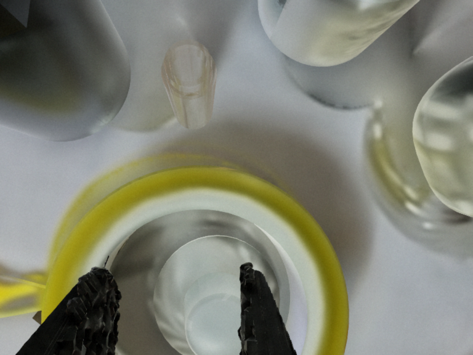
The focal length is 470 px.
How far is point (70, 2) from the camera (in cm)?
11.5
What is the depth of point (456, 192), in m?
0.171
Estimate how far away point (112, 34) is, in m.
0.167
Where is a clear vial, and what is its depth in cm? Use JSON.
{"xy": [180, 72], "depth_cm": 16.8}
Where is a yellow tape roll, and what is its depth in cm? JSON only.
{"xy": [158, 197], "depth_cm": 17.5}
